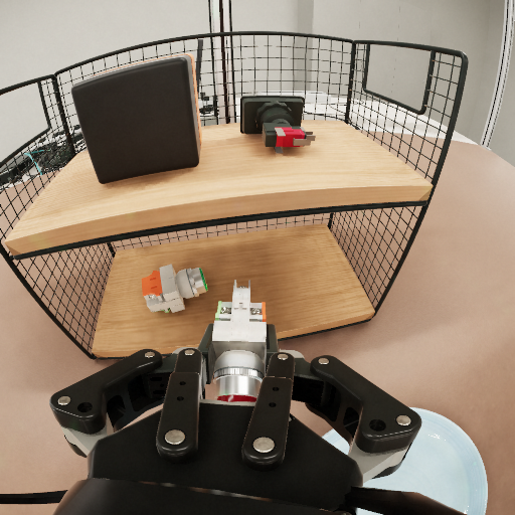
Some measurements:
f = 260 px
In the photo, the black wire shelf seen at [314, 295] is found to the right of the gripper.
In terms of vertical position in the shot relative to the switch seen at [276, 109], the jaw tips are further down.
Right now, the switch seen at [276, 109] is 6.5 in from the gripper tips.
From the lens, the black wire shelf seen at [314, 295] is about 10.4 in away.
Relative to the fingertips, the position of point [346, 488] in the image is lower.
